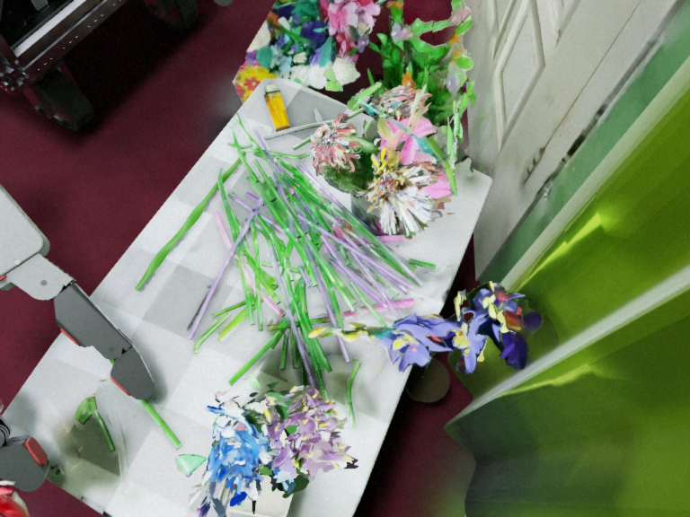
how far is it the purple-blue flower stem at pixel column 420, row 346 to the green rod at pixel column 304, row 180 0.280 m
How far is the green rod at pixel column 304, row 180 from where the picture was taken? 0.711 m
What's the spatial distance between point column 52, row 433 and the potted flowers at pixel column 388, row 190? 0.454 m
what is distance of the lime strip at pixel column 236, row 323 to the camera 0.629 m
what depth is the potted flowers at pixel column 388, row 190 at 0.531 m
Which is at less depth: point column 52, row 433 or point column 278, row 204? point column 52, row 433
closer one? point column 415, row 88 / point column 307, row 276 point column 307, row 276
